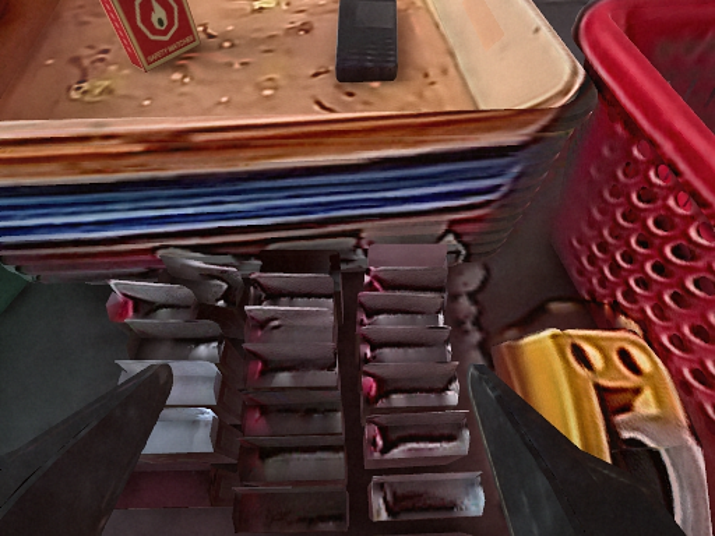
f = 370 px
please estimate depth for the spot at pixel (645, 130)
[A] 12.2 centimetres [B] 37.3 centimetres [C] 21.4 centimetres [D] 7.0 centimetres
[C]
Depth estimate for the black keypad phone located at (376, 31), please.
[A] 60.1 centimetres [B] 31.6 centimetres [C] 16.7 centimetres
[B]
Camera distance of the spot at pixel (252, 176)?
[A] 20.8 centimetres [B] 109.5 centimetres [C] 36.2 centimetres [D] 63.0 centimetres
[A]
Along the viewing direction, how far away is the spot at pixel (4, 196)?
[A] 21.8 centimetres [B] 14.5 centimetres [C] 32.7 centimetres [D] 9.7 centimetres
[A]
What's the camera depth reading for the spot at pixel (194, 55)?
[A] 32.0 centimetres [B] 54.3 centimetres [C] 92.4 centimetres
[A]
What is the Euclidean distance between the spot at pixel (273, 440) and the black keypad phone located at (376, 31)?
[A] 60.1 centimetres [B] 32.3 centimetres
[B]
